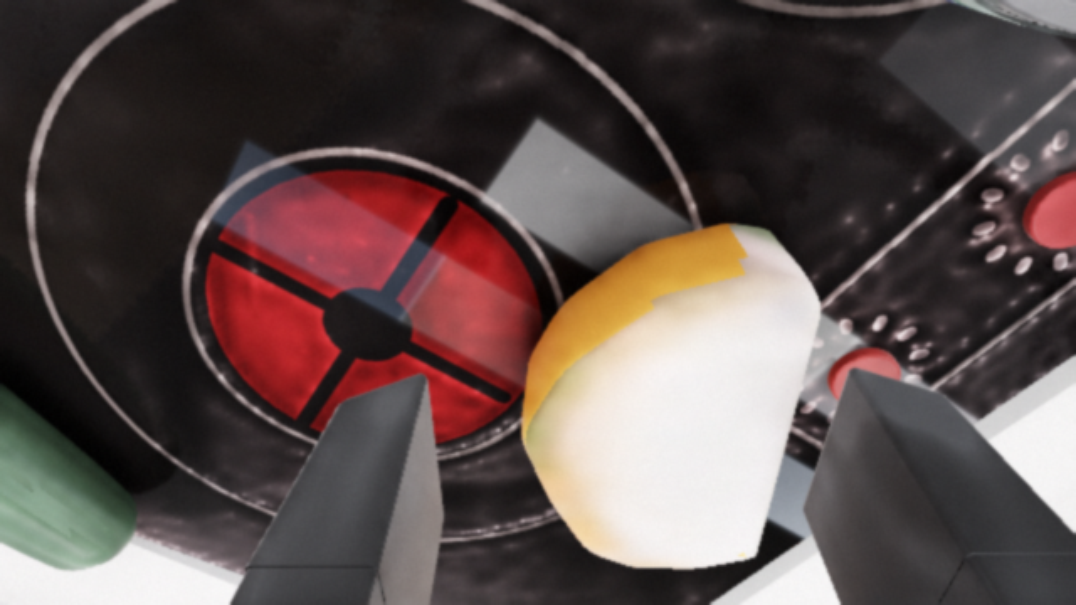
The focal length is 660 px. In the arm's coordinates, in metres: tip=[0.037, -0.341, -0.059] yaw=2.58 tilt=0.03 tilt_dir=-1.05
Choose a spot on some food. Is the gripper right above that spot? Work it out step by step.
Food: pixel (671, 432)
Where the gripper would land: (626, 414)
Error right in the image ≈ 0.007 m
Error up in the image ≈ -0.004 m
Image right, in the arm's axes = (cos(yaw), sin(yaw)) = (cos(2.58), sin(2.58)) = (-0.846, 0.533)
Image up, in the arm's axes = (-sin(yaw), cos(yaw)) = (-0.533, -0.846)
Move = error right × image right + error up × image up = 0.007 × (-0.846, 0.533) + (-0.004) × (-0.533, -0.846) = (-0.004, 0.007) m
New position = tip + move = (0.037, -0.341) + (-0.004, 0.007) = (0.033, -0.334) m
Length of the move = √((-0.004)² + 0.007²) = 0.008 m
Lined up (within 0.02 m)? 0.008 < 0.02, so yes
